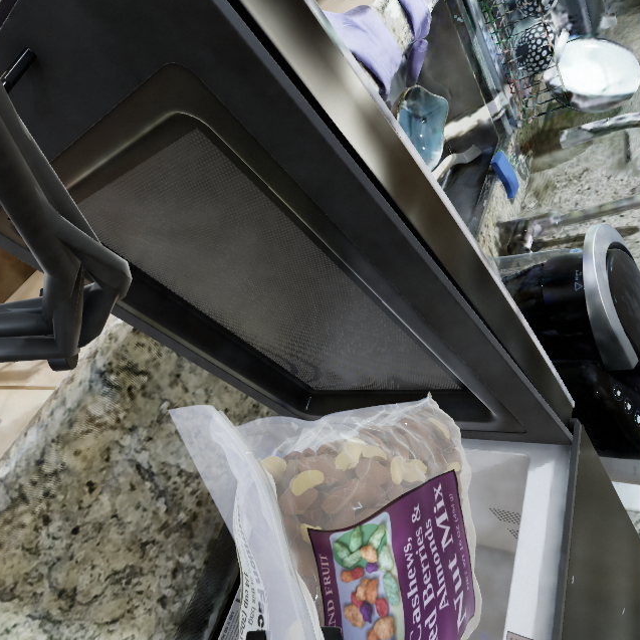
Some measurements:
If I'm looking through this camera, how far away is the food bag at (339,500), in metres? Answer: 0.16 metres
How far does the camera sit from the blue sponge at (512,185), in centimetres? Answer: 116 centimetres
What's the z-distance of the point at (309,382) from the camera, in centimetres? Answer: 42 centimetres
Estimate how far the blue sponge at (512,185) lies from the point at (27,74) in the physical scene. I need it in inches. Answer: 46 inches
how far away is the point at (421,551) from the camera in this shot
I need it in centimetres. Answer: 19 centimetres
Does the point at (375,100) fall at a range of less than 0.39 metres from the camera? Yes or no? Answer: yes
